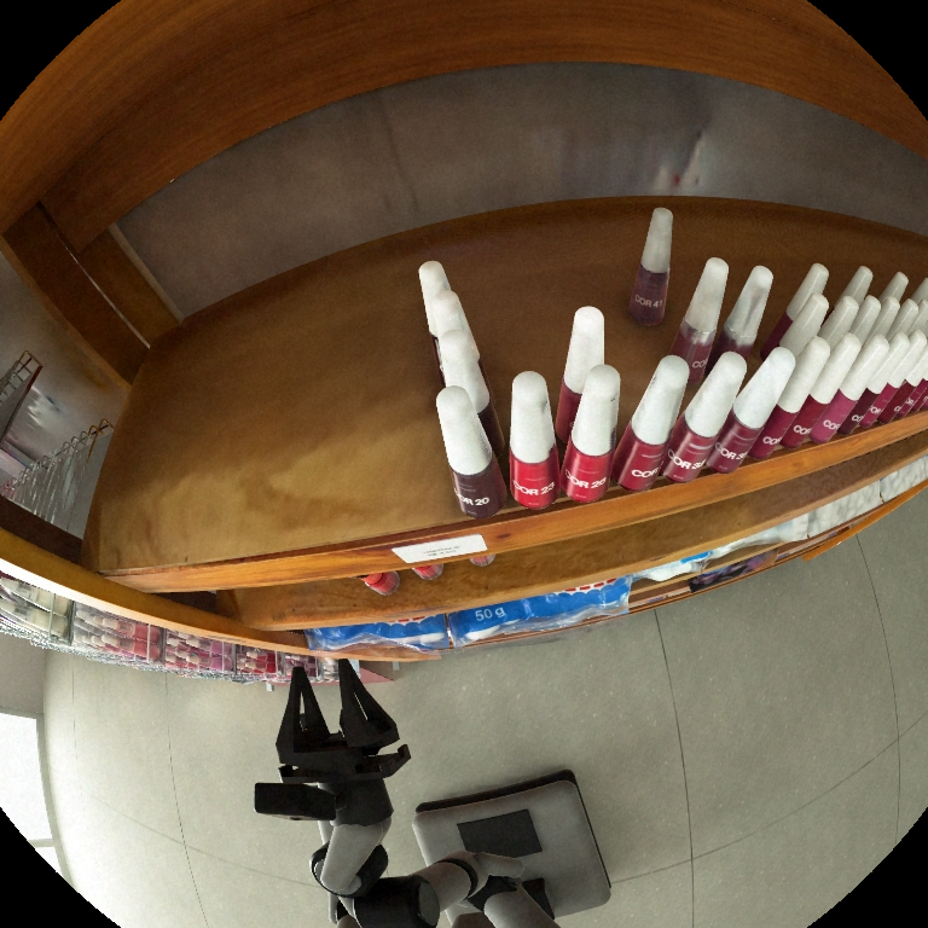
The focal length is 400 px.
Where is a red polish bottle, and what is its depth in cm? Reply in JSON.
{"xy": [596, 448], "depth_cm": 15.6}
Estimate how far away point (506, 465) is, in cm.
21.5
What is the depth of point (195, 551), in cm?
22.4
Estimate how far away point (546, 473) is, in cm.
17.1
